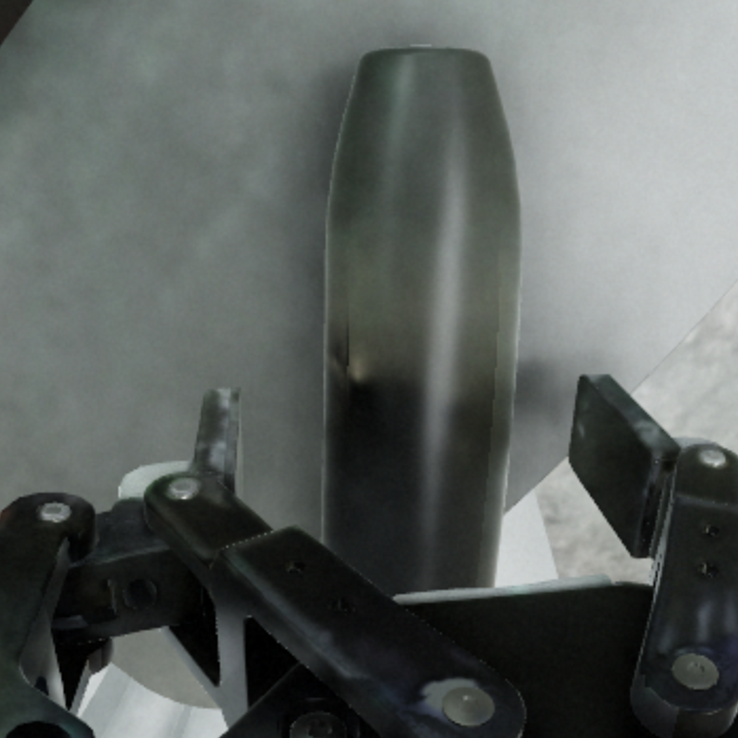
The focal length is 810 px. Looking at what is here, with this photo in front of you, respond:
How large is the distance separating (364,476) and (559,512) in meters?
1.151

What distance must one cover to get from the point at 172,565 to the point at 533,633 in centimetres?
5.2

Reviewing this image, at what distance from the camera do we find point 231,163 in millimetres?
172

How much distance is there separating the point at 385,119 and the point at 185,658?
9.5 centimetres

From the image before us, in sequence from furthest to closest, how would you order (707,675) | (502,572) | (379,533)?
(502,572), (379,533), (707,675)

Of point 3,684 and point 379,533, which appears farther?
point 379,533

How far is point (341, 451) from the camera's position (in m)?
0.157

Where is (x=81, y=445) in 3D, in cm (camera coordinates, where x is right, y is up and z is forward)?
(-7.2, -2.0, 19.4)

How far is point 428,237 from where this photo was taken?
13.7 centimetres

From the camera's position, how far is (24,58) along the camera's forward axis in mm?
165

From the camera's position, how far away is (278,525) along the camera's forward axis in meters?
0.199

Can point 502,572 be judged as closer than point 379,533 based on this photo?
No

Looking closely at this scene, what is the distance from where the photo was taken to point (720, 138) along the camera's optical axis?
167mm

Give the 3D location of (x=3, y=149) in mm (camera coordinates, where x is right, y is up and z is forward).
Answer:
(-86, 52, 172)

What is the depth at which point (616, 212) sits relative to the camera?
0.173 metres

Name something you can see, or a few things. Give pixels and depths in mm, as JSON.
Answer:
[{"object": "black cylinder", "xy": [400, 345], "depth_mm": 143}]

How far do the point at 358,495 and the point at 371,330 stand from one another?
3.3cm

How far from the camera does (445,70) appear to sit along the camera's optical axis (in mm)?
135
